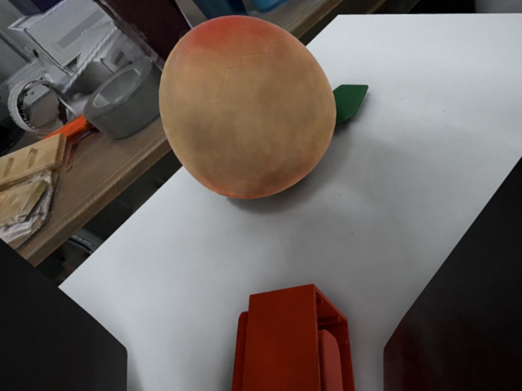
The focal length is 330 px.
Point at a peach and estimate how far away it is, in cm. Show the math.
Pixel: (225, 122)
Endpoints: (168, 57), (320, 158)
Size in the image = √((320 − 168)² + (158 − 57)²) = 182 px
Actual size ≈ 6.7 cm
Distance = focal length × actual size / size in the image = 330 × 6.7 / 182 = 12.1 cm
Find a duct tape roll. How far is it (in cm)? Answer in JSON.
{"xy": [109, 107], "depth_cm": 41.1}
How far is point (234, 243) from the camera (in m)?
0.151
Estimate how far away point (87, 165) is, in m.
0.437
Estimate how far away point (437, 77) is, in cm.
16.1
